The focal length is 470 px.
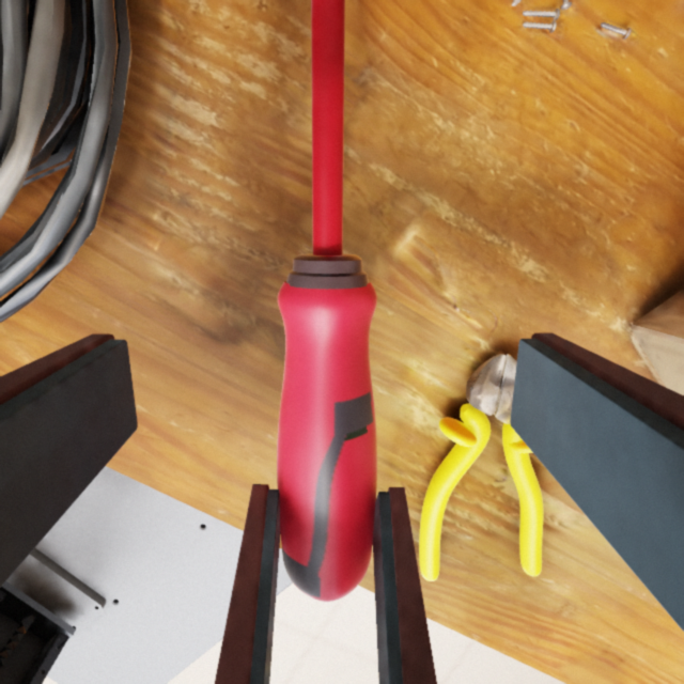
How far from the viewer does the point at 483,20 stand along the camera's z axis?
0.765ft

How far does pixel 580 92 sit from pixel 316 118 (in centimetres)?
20.3

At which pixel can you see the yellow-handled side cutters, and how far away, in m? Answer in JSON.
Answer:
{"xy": [473, 435], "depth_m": 0.277}

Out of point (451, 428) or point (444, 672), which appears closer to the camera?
point (451, 428)

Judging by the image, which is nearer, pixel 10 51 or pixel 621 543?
pixel 621 543

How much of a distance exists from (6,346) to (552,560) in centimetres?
37.8

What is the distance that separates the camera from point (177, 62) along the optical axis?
233mm

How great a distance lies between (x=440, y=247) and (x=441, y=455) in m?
0.133

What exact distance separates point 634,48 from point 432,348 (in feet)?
0.612

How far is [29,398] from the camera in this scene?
0.206ft

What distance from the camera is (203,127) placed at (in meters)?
0.242

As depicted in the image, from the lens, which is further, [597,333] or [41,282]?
[597,333]

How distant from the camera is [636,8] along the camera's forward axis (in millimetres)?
234

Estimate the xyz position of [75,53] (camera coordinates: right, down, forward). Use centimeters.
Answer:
(-10.9, -11.8, 19.0)

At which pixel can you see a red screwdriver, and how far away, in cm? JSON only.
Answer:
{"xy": [311, 311], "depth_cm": 11.3}

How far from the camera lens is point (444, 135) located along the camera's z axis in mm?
247

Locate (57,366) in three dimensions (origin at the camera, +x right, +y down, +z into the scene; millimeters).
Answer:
(-45, 4, 74)

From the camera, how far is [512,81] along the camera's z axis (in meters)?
0.241

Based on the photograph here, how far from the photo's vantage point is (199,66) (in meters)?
0.234
